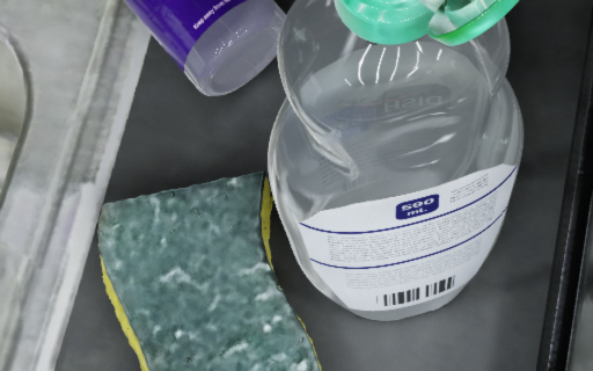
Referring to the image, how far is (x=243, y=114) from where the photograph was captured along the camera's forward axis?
0.58 metres

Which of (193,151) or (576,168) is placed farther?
(193,151)

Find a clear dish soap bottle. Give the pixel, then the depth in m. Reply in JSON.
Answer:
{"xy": [392, 110], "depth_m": 0.364}

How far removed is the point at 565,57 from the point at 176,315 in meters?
0.20

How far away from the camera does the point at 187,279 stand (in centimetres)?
52.4

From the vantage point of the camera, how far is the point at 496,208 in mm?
464

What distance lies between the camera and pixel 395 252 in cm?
46.4

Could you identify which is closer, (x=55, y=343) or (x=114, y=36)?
(x=55, y=343)

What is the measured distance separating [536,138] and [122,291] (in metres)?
0.18

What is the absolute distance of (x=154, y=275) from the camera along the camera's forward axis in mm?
527

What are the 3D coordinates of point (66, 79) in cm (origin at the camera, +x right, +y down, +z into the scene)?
(-9.9, -4.6, 58.7)

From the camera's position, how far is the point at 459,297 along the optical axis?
0.54 m

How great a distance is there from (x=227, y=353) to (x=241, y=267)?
0.04 m

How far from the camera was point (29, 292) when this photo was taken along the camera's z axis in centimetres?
54.8

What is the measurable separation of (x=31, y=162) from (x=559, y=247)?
222 mm

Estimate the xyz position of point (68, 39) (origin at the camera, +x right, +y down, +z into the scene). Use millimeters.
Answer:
(-99, -63, 594)

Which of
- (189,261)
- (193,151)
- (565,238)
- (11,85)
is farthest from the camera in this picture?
(11,85)

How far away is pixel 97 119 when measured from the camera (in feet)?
1.89
